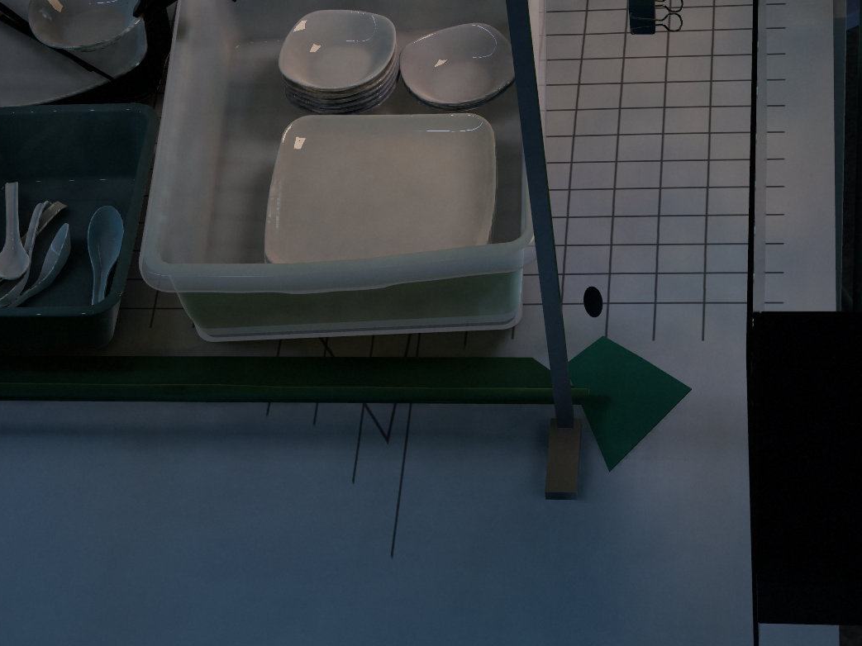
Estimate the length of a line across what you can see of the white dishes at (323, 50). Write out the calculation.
Physical size ~ 12.8 cm
Edge pixels: (280, 50), (394, 50)
Size in pixels = 394 - 280 = 114 px
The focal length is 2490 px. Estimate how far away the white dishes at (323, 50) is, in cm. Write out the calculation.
Depth = focal length * physical size / size in pixels = 2490 * 12.8 / 114 = 279.6 cm
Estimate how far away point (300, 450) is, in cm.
248.5
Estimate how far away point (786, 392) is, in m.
1.943
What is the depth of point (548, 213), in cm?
220.5
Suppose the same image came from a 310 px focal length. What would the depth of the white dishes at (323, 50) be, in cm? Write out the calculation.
Depth = focal length * physical size / size in pixels = 310 * 12.8 / 114 = 34.8 cm
